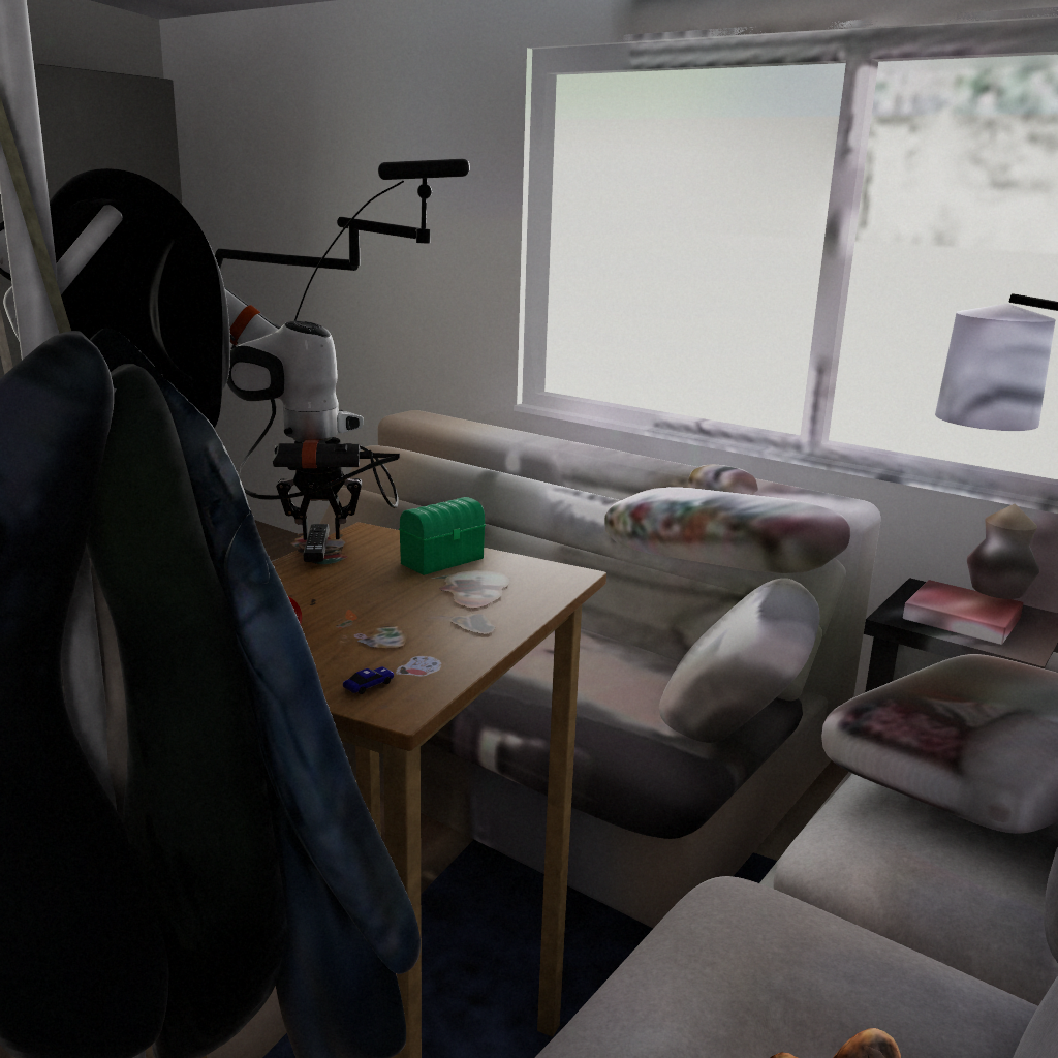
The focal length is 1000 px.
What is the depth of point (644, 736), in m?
2.202
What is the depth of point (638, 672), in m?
2.470
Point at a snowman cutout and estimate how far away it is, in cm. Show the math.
Location: (469, 587)
Edges: (448, 591), (506, 586)
Size in pixels = √((506 − 448)² + (591 − 586)²) = 58 px
Real size ≈ 9.3 cm
Depth = focal length × real size / size in pixels = 1000 × 9.3 / 58 = 160.3 cm
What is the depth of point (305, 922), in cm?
108.0
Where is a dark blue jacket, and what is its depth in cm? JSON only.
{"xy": [267, 815], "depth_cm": 102.6}
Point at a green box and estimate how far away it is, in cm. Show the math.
Location: (429, 540)
Edges: (400, 545), (484, 526)
Size in pixels = √((484 − 400)² + (545 − 526)²) = 86 px
Real size ≈ 14.4 cm
Depth = focal length × real size / size in pixels = 1000 × 14.4 / 86 = 167.4 cm
